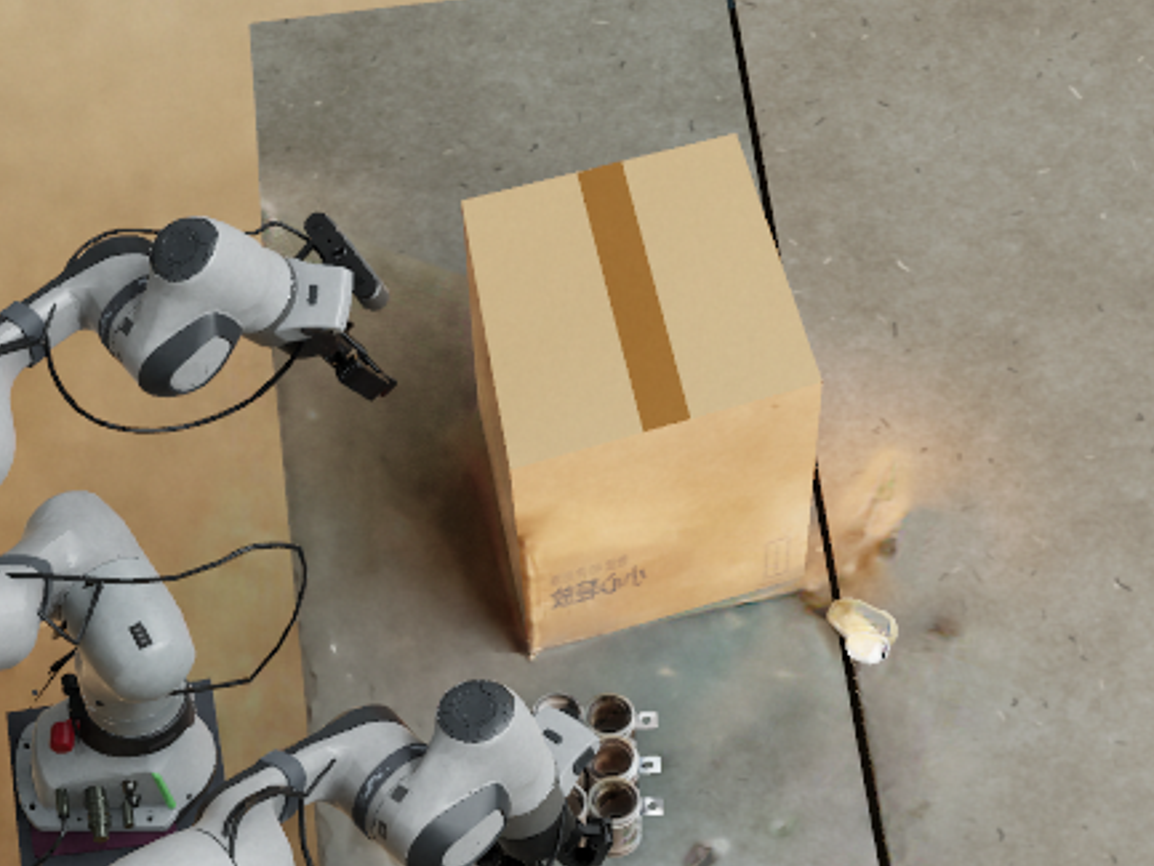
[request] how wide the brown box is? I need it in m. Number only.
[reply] 0.38
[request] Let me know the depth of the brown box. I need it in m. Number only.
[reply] 3.22
